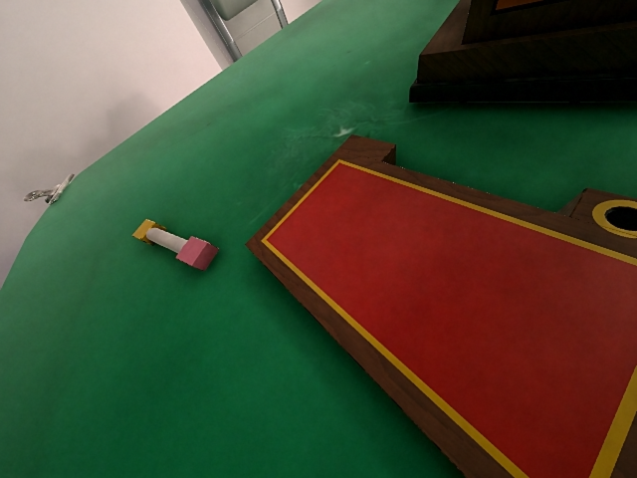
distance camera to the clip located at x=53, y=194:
302 mm
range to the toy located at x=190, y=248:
115 mm
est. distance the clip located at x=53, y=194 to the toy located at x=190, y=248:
401 mm
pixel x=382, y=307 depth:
62 mm
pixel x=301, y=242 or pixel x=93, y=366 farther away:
pixel x=93, y=366
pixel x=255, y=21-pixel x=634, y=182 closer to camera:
pixel x=634, y=182
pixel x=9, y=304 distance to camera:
178 mm
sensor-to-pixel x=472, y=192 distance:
71 mm
